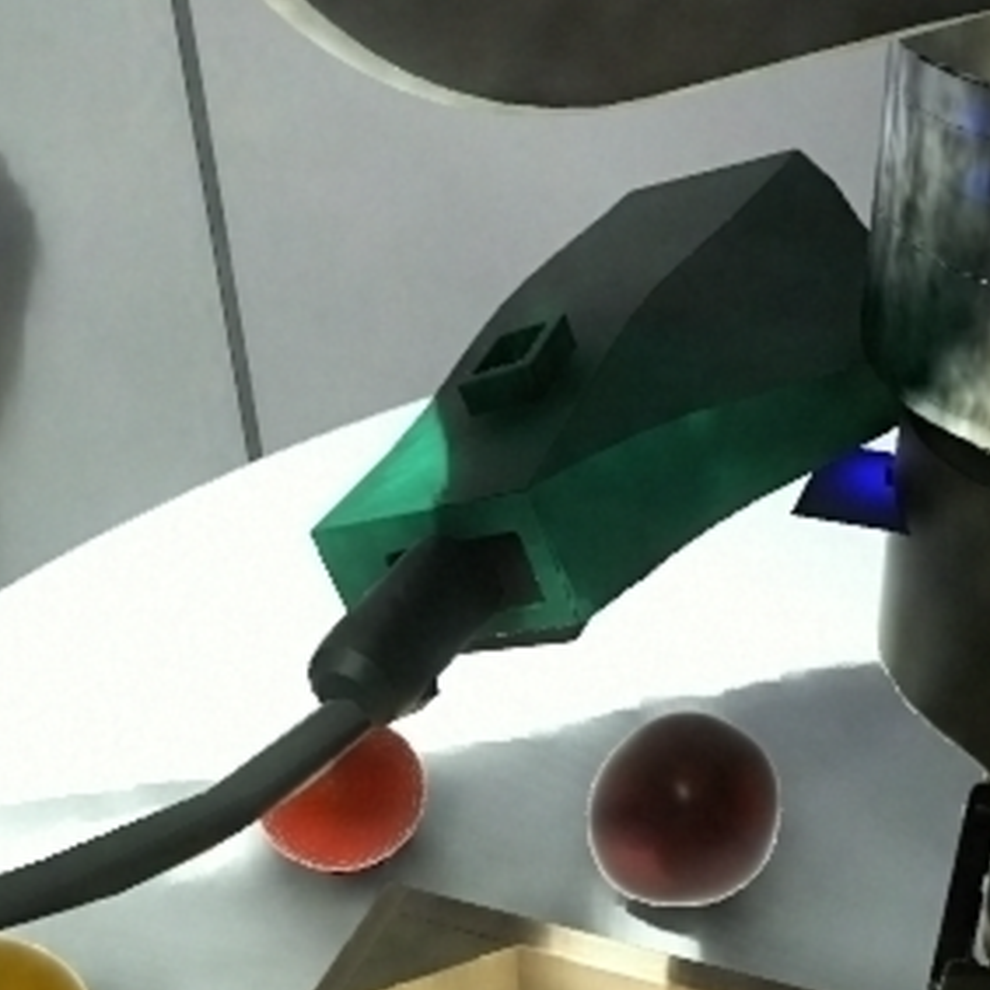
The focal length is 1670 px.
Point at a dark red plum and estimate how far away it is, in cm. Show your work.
Position in the image: (676, 820)
Opposite edges: (683, 710), (683, 905)
Size in pixels = 905 - 710 = 195 px
Real size ≈ 5.0 cm
Distance from the camera = focal length · real size / size in pixels = 1670 · 5.0 / 195 = 42.8 cm
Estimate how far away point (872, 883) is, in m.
0.449
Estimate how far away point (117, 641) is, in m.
0.564
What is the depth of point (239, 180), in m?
1.037
